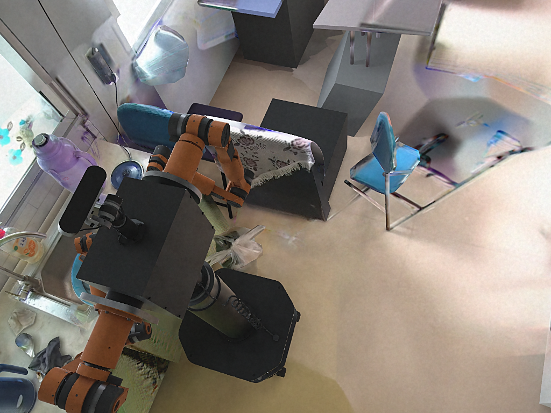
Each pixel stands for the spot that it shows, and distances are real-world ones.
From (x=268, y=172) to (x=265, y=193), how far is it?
0.344 m

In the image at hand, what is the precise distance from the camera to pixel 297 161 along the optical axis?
75.70 inches

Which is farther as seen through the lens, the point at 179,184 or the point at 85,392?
the point at 179,184

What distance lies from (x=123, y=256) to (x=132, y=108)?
45.04 inches

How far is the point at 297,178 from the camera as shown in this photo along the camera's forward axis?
2164 millimetres

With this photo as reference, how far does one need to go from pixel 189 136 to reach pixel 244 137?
0.718 meters

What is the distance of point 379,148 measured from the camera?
6.724ft

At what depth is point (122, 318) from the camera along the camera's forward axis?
1.003 m

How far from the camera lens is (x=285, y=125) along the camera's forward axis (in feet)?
8.222

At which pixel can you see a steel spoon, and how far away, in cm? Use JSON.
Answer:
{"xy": [22, 341], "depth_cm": 169.5}

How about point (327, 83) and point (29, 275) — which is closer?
point (29, 275)

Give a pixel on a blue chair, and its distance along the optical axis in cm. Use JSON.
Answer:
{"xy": [400, 161], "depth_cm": 220.8}

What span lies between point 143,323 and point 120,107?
1.103m

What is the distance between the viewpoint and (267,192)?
2434 mm

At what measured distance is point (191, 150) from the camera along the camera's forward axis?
118.0cm

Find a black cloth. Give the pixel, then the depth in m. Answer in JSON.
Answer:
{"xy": [43, 358], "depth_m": 1.631}

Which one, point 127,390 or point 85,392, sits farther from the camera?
point 127,390

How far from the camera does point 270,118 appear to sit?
2545mm

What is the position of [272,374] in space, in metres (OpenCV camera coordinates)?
(-0.014, 0.790, 2.019)

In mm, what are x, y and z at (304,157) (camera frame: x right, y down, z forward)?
(125, -214, 1865)
